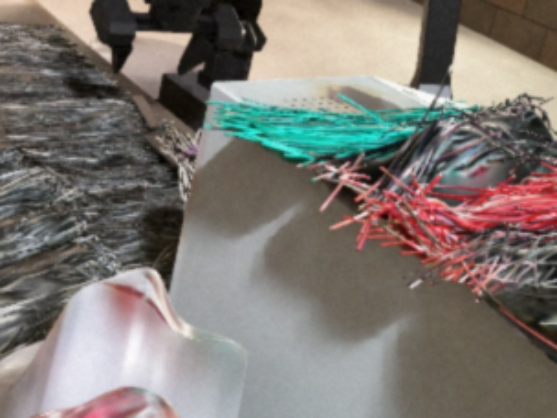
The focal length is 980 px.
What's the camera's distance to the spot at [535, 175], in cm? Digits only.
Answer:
68.3
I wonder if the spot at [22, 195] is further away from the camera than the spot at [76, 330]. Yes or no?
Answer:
Yes
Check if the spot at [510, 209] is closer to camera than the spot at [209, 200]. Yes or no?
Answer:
Yes
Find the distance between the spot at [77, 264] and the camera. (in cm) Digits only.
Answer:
87.4
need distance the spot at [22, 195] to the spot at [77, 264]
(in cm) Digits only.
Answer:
13.0
